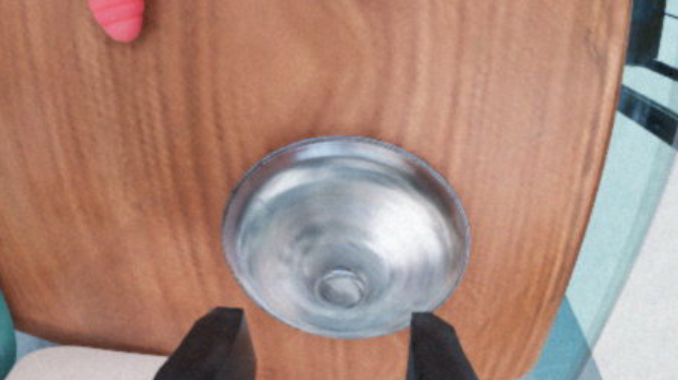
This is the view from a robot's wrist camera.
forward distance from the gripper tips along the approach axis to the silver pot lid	31 millimetres
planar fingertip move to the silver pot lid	right 16 millimetres, up 6 millimetres
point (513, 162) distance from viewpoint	138 millimetres
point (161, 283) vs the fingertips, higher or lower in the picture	higher
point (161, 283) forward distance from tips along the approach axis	46 millimetres
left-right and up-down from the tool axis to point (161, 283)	left 81 millimetres, down 24 millimetres
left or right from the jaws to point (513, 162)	right
